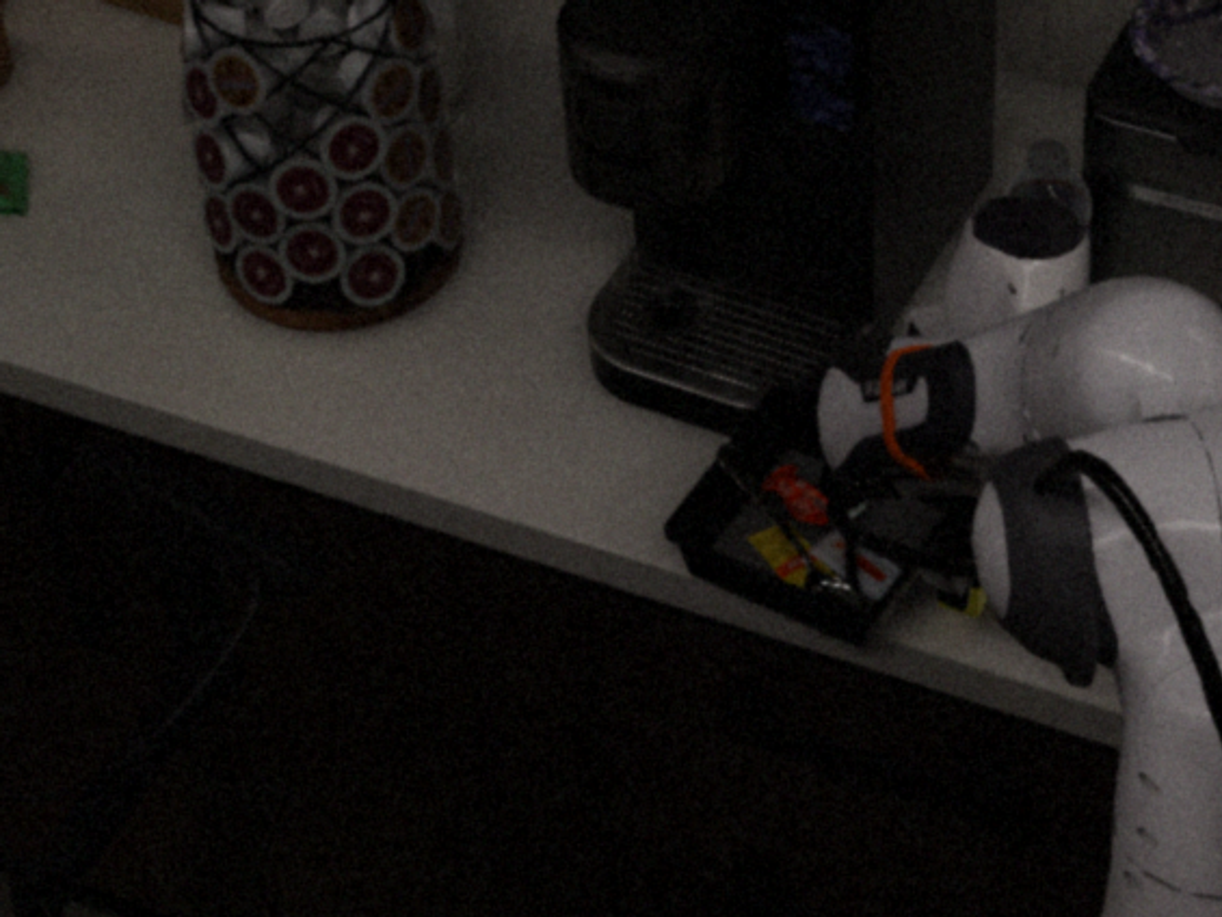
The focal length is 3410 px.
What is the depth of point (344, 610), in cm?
267.3
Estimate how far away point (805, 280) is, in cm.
254.9
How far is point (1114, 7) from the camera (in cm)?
269.1
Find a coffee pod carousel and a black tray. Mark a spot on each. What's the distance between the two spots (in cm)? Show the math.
Coffee pod carousel: pixel (293, 241), depth ~ 255.2 cm
Black tray: pixel (721, 526), depth ~ 245.5 cm
Gap in the image plane ~ 38.5 cm
Depth gap = 255.2 - 245.5 = 9.7 cm
Distance = sqrt(gap in the image plane**2 + depth gap**2) = sqrt(38.5**2 + 9.7**2) = 39.7 cm
